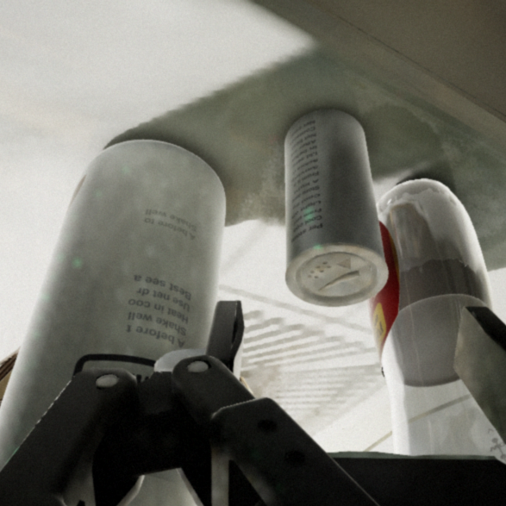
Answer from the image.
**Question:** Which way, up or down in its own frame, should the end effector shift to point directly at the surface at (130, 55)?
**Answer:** up

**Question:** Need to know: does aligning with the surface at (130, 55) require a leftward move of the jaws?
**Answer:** yes

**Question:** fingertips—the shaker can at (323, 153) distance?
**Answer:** 3.9 inches

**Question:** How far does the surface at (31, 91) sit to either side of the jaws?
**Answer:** 5.4 inches left

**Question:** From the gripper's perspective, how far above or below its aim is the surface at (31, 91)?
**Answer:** 2.5 inches up

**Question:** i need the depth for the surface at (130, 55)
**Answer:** 9.5 inches

